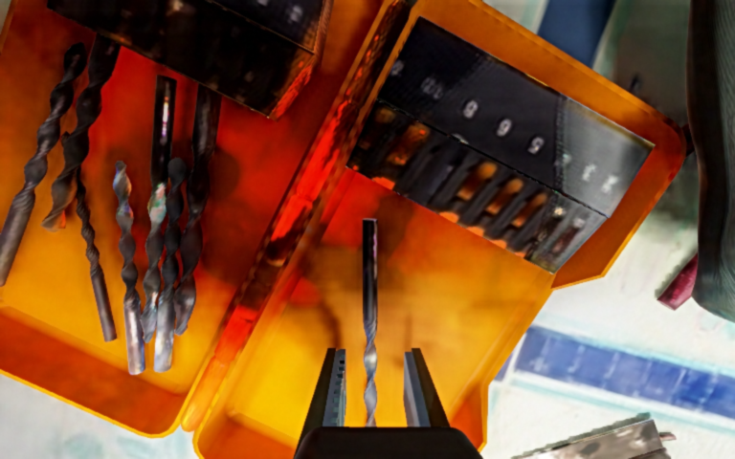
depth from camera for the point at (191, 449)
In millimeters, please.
~154 mm
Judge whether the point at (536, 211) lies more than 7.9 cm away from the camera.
Yep
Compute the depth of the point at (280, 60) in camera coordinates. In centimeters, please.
~10.5 cm
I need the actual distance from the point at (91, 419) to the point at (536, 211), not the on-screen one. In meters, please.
~0.219 m
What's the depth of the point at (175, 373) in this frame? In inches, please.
~5.6 in
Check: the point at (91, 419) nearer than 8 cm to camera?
Nope
